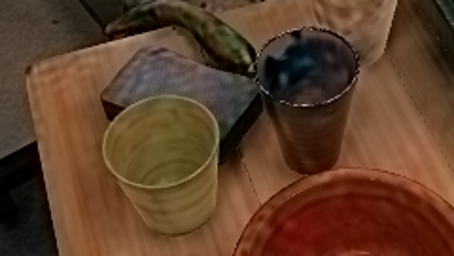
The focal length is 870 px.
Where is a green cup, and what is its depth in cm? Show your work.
Location: (146, 154)
Edges: (160, 96), (160, 232)
Apparent size = 232 − 96 = 136 px
True size ≈ 10.0 cm
Depth = focal length × true size / apparent size = 870 × 10.0 / 136 = 64.0 cm
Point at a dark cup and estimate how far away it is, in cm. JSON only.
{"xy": [307, 112], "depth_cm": 60.1}
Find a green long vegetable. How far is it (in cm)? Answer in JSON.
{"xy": [237, 52], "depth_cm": 73.1}
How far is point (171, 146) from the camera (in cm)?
66.0
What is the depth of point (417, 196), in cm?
59.4
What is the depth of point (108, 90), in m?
0.705
